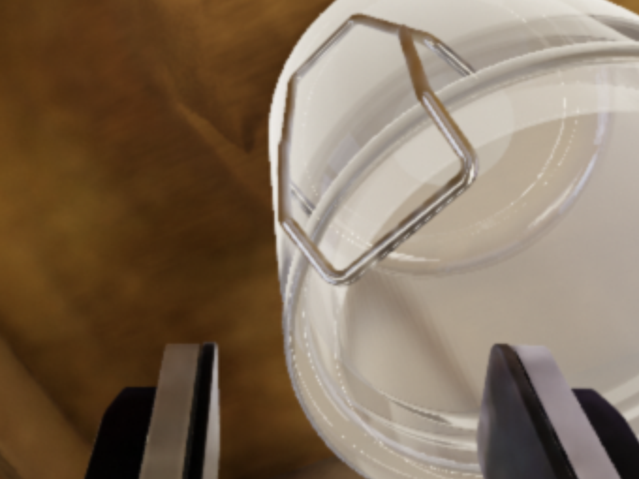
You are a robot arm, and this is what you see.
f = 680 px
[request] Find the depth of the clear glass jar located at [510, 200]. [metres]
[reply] 0.196 m
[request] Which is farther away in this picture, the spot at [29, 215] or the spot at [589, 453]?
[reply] the spot at [29, 215]
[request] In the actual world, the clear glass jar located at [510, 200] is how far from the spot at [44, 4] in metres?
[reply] 0.135 m
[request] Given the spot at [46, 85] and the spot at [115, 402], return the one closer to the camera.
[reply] the spot at [115, 402]
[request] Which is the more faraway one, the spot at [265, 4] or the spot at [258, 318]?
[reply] the spot at [258, 318]
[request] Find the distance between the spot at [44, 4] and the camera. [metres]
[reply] 0.160 m
